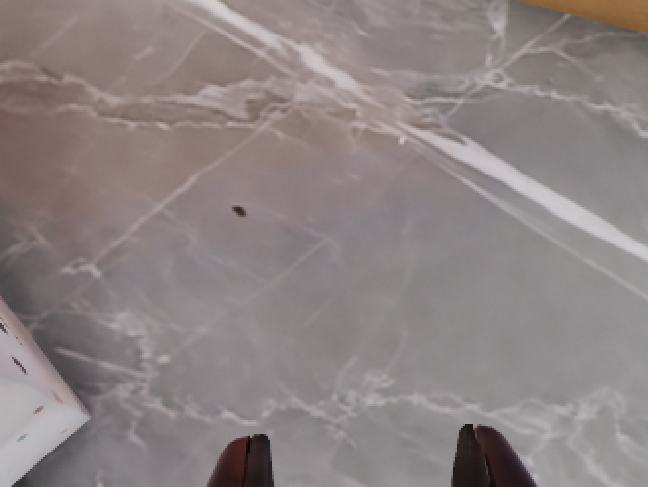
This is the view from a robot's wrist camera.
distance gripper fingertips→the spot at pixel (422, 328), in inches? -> 5.8 inches
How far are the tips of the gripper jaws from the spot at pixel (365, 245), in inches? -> 6.1 inches
